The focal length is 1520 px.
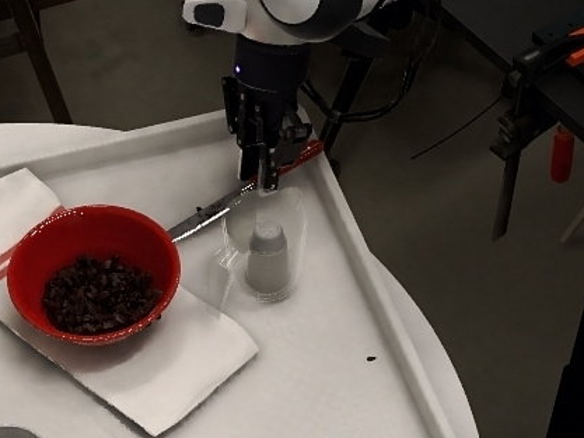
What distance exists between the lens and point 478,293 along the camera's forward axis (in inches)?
95.15

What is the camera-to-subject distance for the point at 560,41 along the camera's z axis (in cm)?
142.1

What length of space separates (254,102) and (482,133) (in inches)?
47.24

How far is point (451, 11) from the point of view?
1.51 metres

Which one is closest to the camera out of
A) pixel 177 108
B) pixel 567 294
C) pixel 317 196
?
pixel 317 196

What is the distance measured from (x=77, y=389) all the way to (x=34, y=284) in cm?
11.4

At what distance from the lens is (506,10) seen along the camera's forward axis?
1511 mm

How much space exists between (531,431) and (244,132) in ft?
2.99

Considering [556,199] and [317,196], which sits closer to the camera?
[317,196]

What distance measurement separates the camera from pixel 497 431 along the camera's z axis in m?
2.25

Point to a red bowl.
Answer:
(56, 232)

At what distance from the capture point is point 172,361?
55.94 inches

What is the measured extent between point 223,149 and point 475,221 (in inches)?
38.61

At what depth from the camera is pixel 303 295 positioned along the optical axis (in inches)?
58.43

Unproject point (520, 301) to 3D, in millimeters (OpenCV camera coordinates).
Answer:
(359, 130, 2407)

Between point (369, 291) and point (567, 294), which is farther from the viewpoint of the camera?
point (567, 294)

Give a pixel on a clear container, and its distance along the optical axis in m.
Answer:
(255, 286), 1.451 m

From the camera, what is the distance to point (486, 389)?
2.30 meters

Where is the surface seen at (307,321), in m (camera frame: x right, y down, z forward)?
(0.015, 0.098, 1.464)
